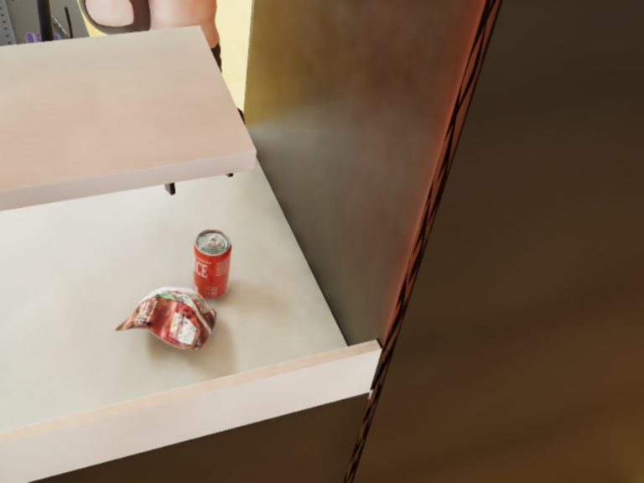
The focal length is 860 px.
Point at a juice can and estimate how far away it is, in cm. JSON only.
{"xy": [217, 282], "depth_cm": 130.8}
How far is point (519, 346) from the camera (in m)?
1.328
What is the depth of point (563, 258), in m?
1.186
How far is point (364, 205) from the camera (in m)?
1.156
